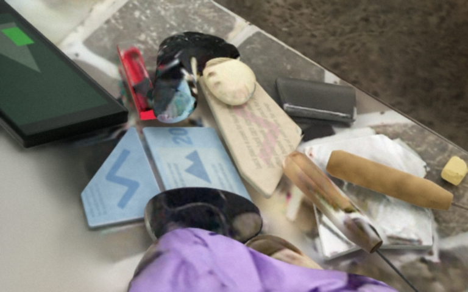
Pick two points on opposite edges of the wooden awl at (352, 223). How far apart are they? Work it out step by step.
True span: about 2.1 cm
Edges: (342, 234), (363, 213)
Apparent span = sqrt((363 - 342)^2 + (234 - 213)^2) = 30 px
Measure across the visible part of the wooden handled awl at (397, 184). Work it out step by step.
True span: about 2.1 cm
Edges: (393, 197), (403, 171)
Apparent span = sqrt((403 - 393)^2 + (197 - 171)^2) = 28 px
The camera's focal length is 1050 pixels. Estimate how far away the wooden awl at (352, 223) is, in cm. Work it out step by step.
Depth = focal length * true span / apparent span = 1050 * 2.1 / 30 = 73.5 cm
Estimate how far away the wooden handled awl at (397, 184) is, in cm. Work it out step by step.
Depth = focal length * true span / apparent span = 1050 * 2.1 / 28 = 78.8 cm
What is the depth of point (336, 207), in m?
0.753
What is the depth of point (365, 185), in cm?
77.7
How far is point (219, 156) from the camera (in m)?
0.796
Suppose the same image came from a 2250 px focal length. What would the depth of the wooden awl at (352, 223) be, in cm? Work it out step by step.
Depth = focal length * true span / apparent span = 2250 * 2.1 / 30 = 157.5 cm
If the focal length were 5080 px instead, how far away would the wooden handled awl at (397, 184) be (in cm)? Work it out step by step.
Depth = focal length * true span / apparent span = 5080 * 2.1 / 28 = 381.0 cm
